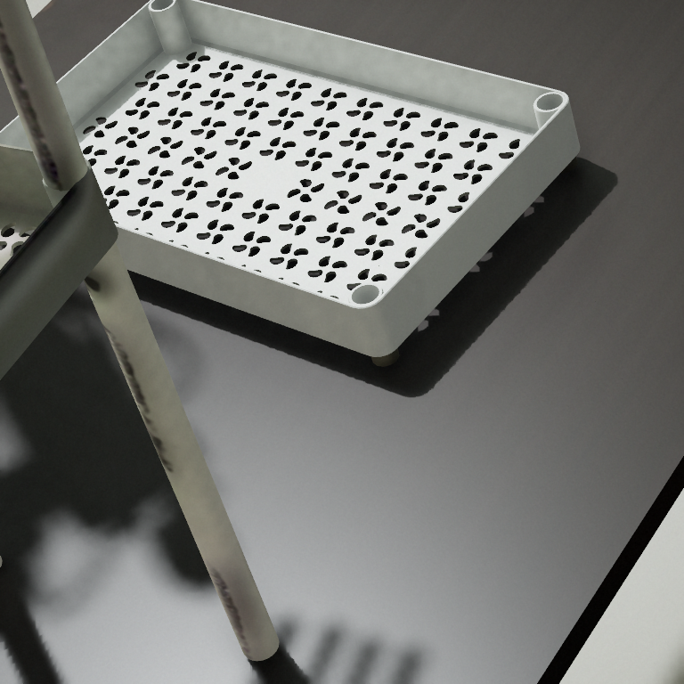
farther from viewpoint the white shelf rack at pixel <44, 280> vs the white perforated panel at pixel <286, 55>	white perforated panel
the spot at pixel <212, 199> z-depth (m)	1.24
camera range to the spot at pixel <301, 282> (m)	1.17
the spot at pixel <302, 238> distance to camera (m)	1.19
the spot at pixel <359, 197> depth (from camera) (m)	1.21
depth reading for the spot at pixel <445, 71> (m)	1.23
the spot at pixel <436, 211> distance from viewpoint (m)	1.18
